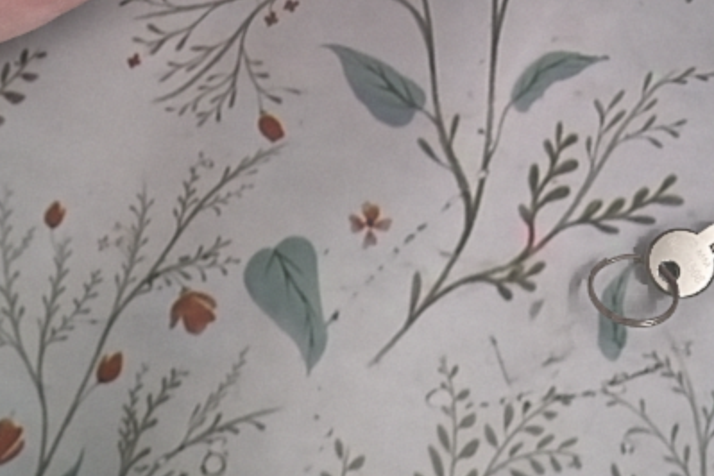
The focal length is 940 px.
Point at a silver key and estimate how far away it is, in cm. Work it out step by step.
Pixel: (700, 255)
Opposite edges: (679, 227), (706, 288)
Size in pixels = √((706 - 679)² + (288 - 227)²) = 67 px
True size ≈ 1.6 cm
Distance = focal length × true size / size in pixels = 940 × 1.6 / 67 = 22.4 cm
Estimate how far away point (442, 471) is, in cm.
21.7
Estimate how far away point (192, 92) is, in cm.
25.5
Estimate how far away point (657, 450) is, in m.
0.214
